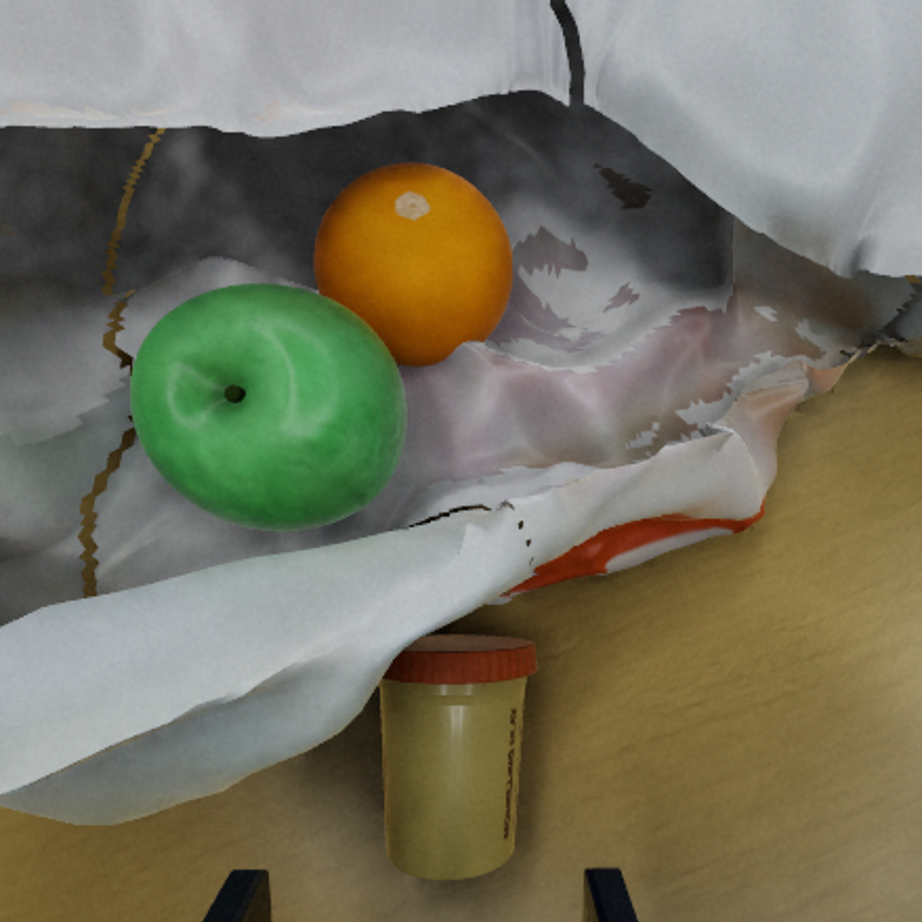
The width of the yellow container located at 425,818 is 37 mm.
Between the orange located at 458,267 and the yellow container located at 425,818, the one that lies farther from the camera is the orange.
A straight line from the yellow container located at 425,818 to the orange located at 458,267 would be 163 mm long.
